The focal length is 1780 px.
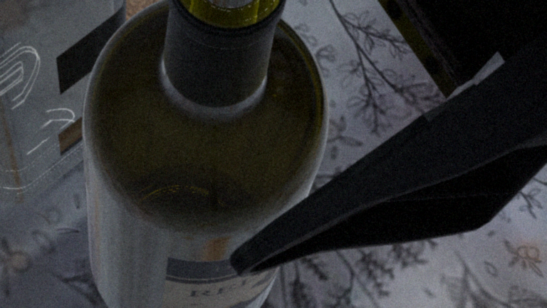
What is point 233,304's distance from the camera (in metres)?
0.639

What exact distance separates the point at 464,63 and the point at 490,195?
0.040 metres

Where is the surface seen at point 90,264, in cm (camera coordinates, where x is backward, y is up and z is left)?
(-70.9, -4.4, 7.3)

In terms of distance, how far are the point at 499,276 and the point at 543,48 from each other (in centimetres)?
29.7

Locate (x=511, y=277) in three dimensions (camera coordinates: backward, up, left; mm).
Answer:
(-721, -50, -96)

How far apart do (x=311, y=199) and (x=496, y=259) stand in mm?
268

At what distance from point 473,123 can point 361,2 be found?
0.994 feet

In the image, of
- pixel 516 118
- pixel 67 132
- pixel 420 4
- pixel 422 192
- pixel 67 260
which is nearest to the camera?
pixel 516 118

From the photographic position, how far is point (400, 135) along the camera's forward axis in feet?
1.506

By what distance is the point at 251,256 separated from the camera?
0.473m

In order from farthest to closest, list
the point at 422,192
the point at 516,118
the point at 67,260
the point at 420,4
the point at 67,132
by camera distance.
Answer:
1. the point at 67,260
2. the point at 67,132
3. the point at 420,4
4. the point at 422,192
5. the point at 516,118

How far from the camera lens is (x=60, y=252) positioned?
2.328ft

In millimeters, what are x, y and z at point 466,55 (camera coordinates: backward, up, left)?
(-514, 28, -56)

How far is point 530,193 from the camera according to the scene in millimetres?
731

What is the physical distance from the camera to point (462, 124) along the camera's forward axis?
452 millimetres

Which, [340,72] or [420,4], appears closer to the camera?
[420,4]

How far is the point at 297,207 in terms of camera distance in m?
0.469

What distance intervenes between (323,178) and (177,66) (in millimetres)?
260

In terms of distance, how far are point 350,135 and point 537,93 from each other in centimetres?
29.5

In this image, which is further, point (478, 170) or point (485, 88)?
point (478, 170)

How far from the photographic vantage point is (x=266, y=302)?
0.710m

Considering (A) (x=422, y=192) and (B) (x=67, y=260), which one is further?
(B) (x=67, y=260)

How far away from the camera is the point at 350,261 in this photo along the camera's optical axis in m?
0.717
